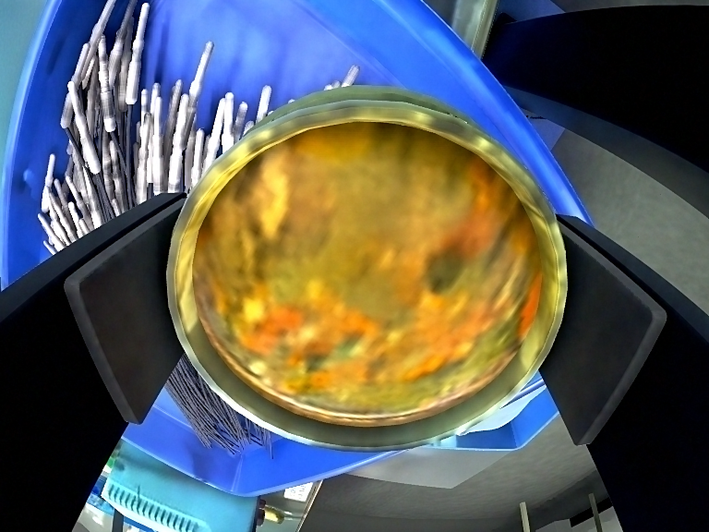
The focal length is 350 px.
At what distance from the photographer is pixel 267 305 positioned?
54 mm

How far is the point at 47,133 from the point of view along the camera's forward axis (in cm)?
10.5

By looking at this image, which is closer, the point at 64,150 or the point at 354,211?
the point at 354,211

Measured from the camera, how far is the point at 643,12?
199 mm

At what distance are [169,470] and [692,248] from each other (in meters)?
1.70

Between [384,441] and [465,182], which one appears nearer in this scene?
[465,182]

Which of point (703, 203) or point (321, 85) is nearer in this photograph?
point (321, 85)

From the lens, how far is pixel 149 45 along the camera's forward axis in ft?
0.36

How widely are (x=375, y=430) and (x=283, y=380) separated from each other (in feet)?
0.08

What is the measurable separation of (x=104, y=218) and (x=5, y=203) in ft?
0.20

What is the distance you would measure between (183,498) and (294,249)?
1.169 feet

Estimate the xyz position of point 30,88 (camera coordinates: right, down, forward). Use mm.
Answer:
(-126, -69, 79)

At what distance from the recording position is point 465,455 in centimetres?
84.1

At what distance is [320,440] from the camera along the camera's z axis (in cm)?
6.7

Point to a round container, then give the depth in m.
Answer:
[330,292], 0.052 m

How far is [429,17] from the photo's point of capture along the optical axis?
0.232 feet

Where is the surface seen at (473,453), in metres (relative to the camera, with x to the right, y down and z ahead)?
(0.332, 0.523, 0.830)

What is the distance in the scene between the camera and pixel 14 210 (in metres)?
0.11
